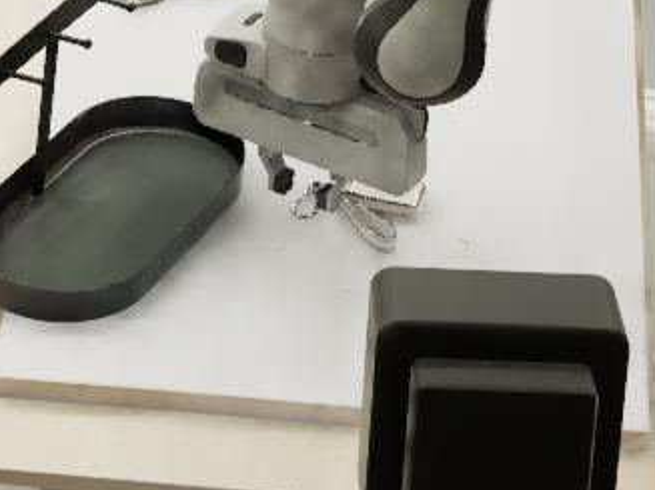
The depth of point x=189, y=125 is 9.9 ft.
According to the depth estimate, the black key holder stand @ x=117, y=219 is 9.5 ft from the camera.
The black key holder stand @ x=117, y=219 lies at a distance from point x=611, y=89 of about 1.6 ft.
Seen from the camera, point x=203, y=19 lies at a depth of 10.4 ft.
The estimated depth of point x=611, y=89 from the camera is 10.2 ft.
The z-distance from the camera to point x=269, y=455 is 8.9 ft.
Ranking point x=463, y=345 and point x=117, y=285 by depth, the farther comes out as point x=117, y=285.
